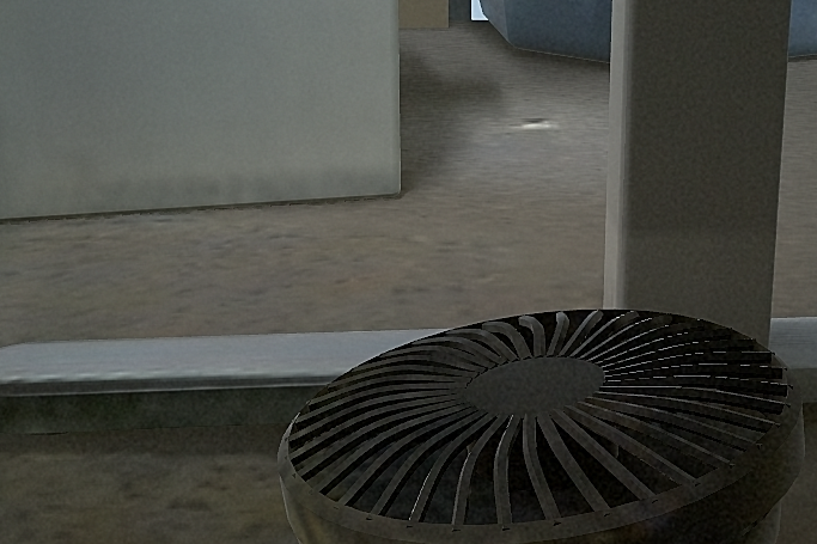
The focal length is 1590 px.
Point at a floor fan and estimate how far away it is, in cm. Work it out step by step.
Pixel: (486, 423)
Edges: (279, 478), (795, 478)
Span in the image = 795 - 279 = 516 px
True span ~ 19.1 cm
Depth = focal length * true span / span in the image = 1590 * 19.1 / 516 = 58.9 cm
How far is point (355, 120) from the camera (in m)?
1.16
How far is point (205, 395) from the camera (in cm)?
75.7
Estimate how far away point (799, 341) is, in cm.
82.5
